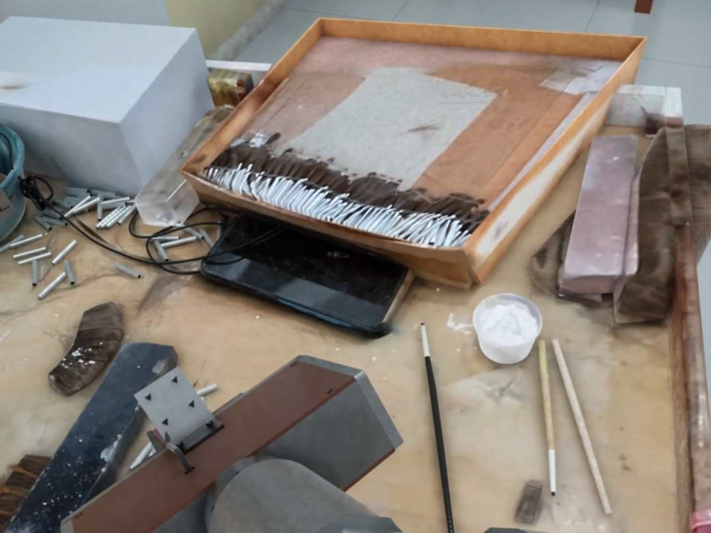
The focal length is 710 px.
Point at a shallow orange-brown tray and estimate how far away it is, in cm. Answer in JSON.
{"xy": [442, 119], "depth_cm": 69.5}
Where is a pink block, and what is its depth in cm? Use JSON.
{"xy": [593, 239], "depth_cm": 57.9}
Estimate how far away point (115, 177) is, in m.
0.707
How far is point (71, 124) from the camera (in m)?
0.671
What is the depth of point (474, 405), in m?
0.518
